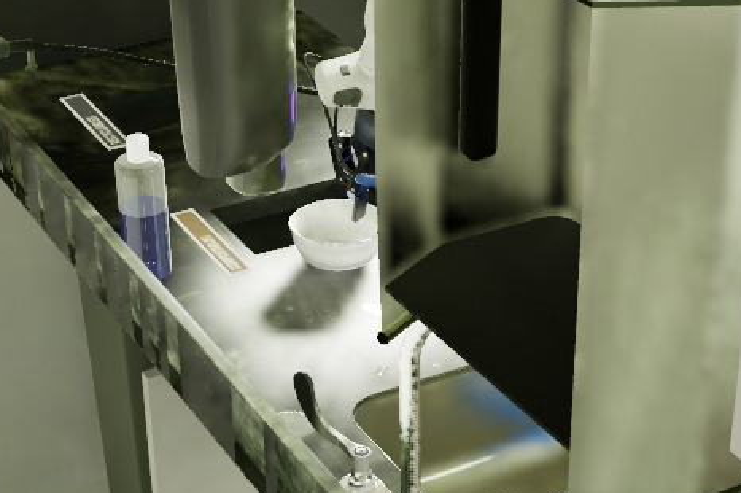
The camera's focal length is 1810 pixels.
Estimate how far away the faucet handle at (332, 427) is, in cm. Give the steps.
Physical span ≈ 12.1 cm
Opposite edges: (292, 378), (367, 469)
Span in pixels = √((367 - 292)² + (469 - 378)²) = 118 px
Distance = focal length · physical span / span in pixels = 1810 · 12.1 / 118 = 185.6 cm
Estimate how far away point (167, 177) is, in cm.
240.0
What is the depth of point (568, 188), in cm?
147.9
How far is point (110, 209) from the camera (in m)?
2.33
